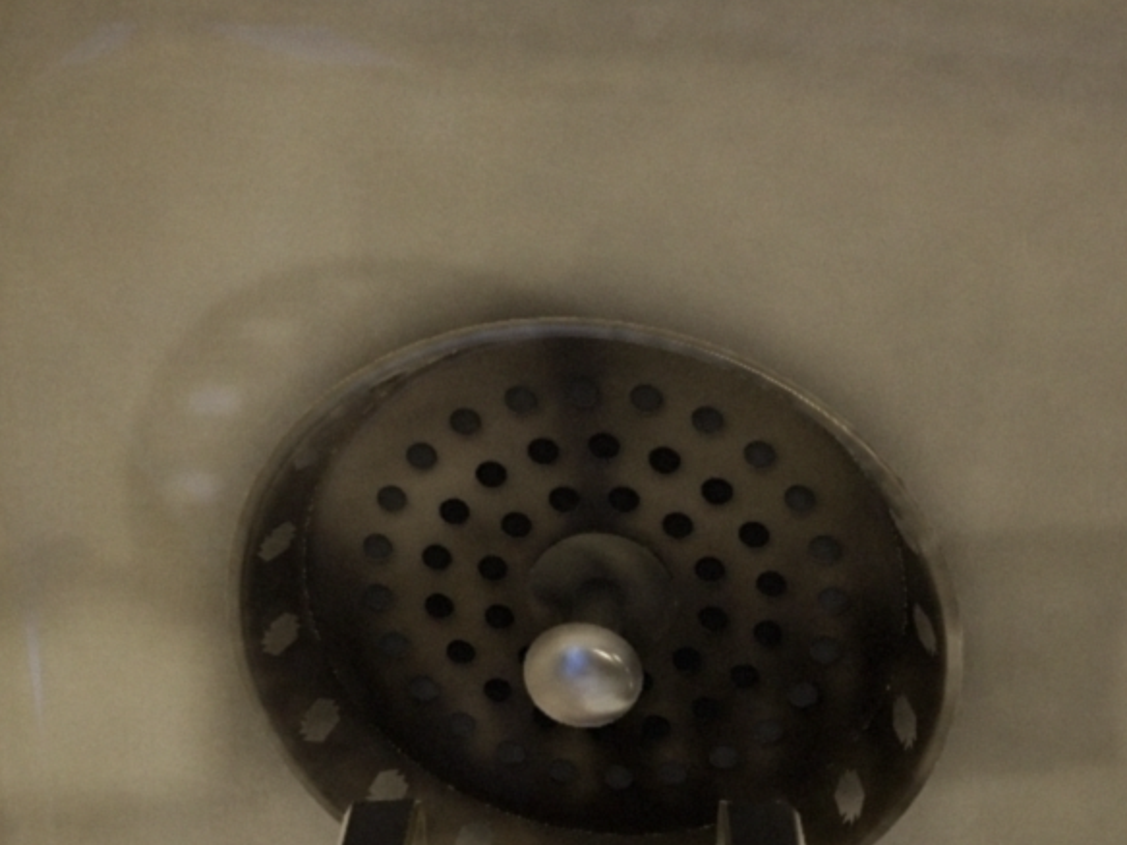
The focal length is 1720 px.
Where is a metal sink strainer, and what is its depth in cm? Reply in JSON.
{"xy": [602, 548], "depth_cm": 19.7}
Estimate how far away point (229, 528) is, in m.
0.216
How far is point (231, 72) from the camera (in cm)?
19.0
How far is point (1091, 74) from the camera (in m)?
0.185
